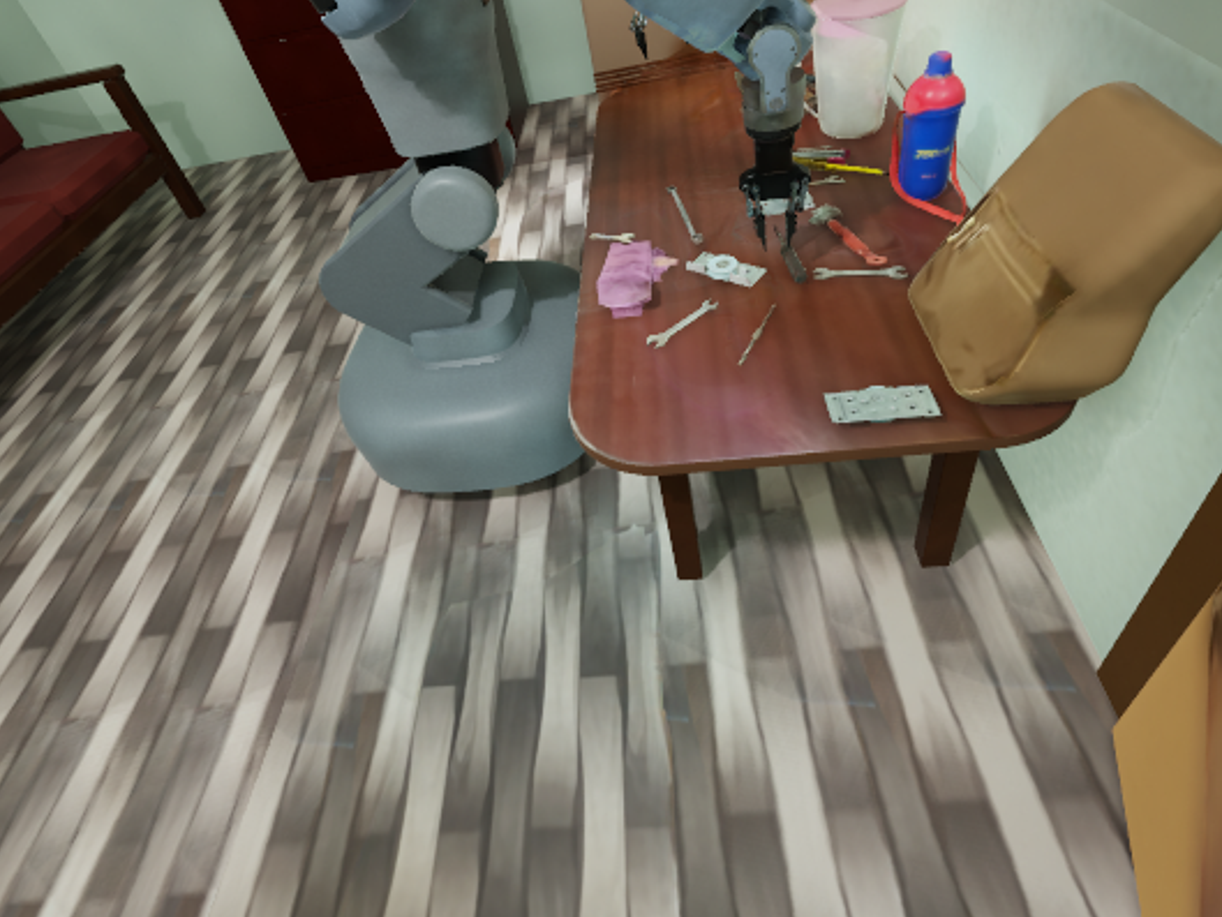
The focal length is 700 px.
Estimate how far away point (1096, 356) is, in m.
0.712
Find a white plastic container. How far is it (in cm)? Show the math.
Pixel: (862, 81)
Endpoints: (835, 135), (858, 20)
Apparent size = √((858 - 835)² + (135 - 20)²) = 117 px
True size ≈ 20.7 cm
Depth = focal length · true size / apparent size = 700 · 20.7 / 117 = 123.8 cm
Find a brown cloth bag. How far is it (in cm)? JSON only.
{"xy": [1142, 204], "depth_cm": 64.9}
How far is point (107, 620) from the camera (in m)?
1.428
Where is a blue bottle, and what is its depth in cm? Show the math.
Pixel: (927, 179)
Endpoints: (928, 115), (928, 211)
Apparent size = 211 - 115 = 96 px
True size ≈ 14.7 cm
Depth = focal length · true size / apparent size = 700 · 14.7 / 96 = 107.2 cm
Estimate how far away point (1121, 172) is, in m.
0.682
